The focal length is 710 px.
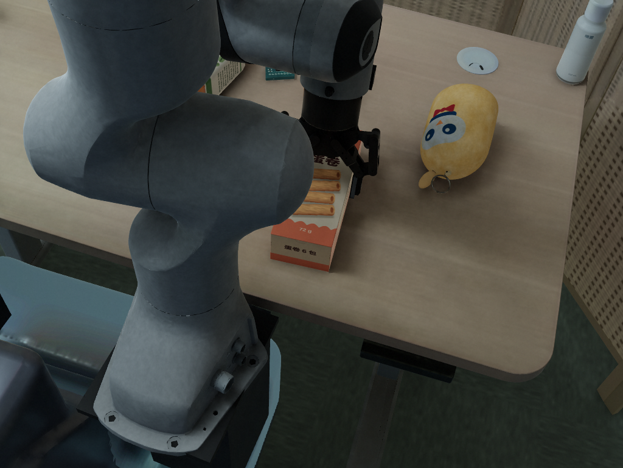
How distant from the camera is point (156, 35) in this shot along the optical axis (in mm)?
449

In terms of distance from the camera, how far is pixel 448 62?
49.47 inches

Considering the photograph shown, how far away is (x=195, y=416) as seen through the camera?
810mm

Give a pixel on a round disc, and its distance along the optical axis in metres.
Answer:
[485, 58], 1.264 metres

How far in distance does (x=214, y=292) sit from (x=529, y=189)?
1.861 feet

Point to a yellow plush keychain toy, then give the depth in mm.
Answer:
(459, 124), 1027 mm

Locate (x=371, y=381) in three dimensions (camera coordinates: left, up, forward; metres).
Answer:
(-0.140, -0.343, 1.667)

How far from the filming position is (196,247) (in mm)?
648

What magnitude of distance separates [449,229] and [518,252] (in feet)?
0.332

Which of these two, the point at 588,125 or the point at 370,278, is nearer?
the point at 370,278

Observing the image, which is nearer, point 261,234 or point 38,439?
point 38,439

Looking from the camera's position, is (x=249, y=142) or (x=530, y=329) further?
(x=530, y=329)

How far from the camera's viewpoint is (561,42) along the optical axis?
167.9 centimetres

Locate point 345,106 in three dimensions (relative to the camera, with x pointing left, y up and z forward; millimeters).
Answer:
(-42, 157, 884)

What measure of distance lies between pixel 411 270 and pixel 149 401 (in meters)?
0.398

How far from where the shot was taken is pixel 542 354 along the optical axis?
91.3 cm

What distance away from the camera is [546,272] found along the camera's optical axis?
992 millimetres

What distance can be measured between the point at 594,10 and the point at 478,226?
0.412m

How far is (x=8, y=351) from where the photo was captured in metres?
0.843
